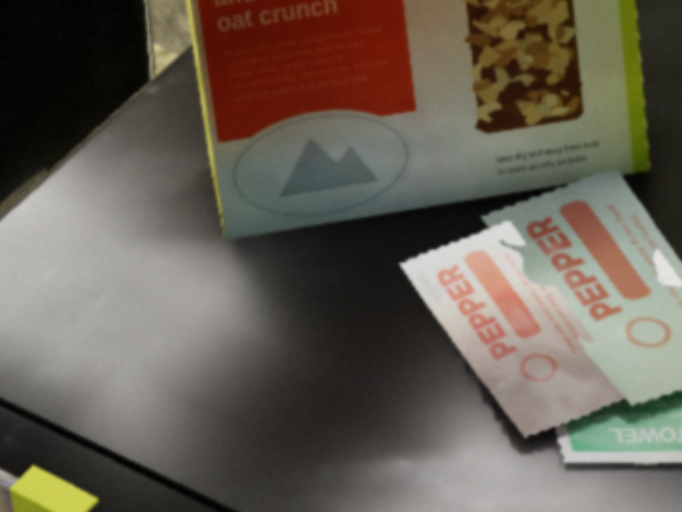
(1) How far from the spot at <89, 112> is the packet at <537, 369>?
Solution: 0.30 m.
(2) Can you estimate how far the spot at <95, 84> is from the spot at <282, 337>?
Solution: 0.24 m.
(3) What's the camera depth reading for the packet at <537, 369>?
Solution: 1.91 m.
